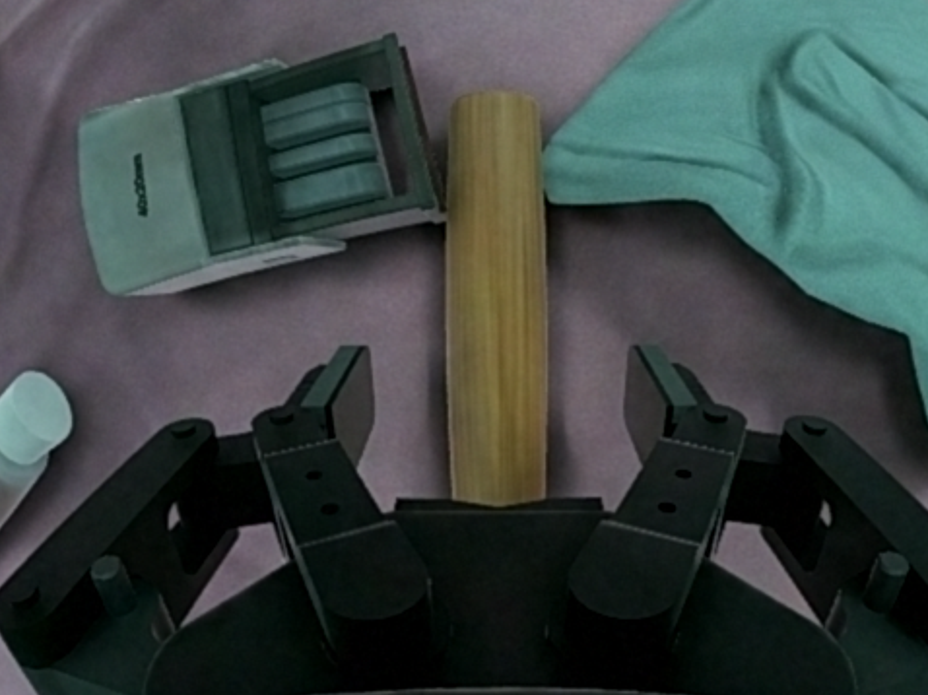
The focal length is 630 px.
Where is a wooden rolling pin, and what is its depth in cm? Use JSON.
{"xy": [492, 241], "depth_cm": 16.8}
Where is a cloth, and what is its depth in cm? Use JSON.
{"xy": [800, 105], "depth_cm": 17.8}
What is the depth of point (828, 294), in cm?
14.4
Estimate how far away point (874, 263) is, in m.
0.145
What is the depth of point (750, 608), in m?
0.067
